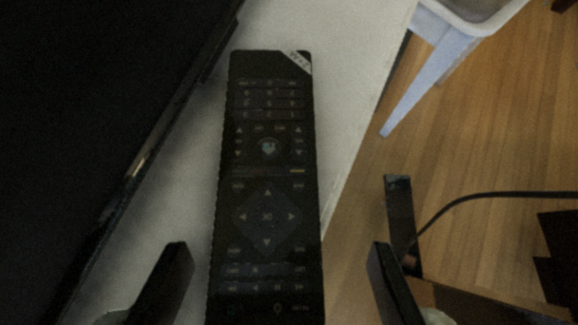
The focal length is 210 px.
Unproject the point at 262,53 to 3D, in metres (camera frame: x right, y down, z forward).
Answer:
(-0.017, -0.072, 0.142)

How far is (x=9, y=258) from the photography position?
0.249 feet

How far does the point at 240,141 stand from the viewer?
0.12 m

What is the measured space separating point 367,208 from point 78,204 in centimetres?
77.5

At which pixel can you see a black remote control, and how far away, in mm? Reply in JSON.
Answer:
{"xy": [283, 198], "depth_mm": 111}

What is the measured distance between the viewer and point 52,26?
79 millimetres

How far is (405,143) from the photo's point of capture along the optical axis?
84.1cm

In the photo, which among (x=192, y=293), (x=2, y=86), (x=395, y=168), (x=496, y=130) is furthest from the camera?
(x=496, y=130)

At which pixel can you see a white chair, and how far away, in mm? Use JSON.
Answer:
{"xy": [459, 43], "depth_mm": 454}

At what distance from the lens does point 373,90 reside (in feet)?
0.54

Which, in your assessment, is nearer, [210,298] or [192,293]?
[210,298]

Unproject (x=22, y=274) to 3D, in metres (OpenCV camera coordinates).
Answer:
(-0.098, 0.041, 0.080)

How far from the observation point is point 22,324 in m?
0.08

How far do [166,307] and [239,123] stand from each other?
92 millimetres

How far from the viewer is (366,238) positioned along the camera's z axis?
0.72 m

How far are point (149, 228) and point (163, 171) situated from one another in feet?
0.12

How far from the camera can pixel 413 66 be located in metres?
0.97

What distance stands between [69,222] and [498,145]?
1.20 m

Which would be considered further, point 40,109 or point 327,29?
point 327,29
